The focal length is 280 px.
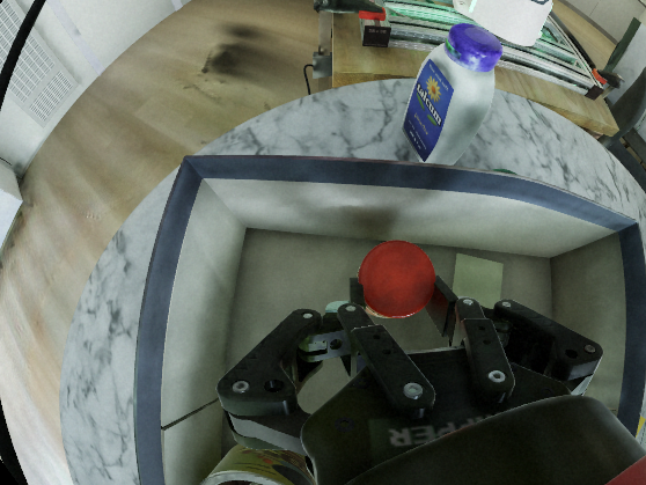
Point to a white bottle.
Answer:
[453,89]

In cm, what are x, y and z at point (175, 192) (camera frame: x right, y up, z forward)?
(-7.3, 2.4, 12.5)

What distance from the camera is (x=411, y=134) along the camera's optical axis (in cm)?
24.2

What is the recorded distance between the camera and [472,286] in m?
0.22

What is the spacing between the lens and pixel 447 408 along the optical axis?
0.204ft

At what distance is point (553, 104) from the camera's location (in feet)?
1.04

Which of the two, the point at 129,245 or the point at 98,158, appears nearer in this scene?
the point at 129,245

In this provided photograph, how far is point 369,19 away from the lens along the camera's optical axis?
305 millimetres

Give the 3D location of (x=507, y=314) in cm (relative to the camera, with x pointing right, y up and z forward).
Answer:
(8.1, -3.3, 10.3)

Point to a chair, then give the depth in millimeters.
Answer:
[632,139], 624 millimeters

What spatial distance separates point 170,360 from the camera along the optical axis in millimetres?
130

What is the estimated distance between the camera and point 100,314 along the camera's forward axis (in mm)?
223

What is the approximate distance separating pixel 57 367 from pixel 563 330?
1766 mm

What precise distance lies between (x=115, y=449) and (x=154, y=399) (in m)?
0.21

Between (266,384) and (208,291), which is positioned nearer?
(266,384)

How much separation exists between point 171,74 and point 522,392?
1.88 metres

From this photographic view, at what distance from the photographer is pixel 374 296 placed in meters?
0.15

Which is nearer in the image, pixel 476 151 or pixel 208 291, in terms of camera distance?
pixel 208 291

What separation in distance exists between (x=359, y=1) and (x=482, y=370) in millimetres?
425
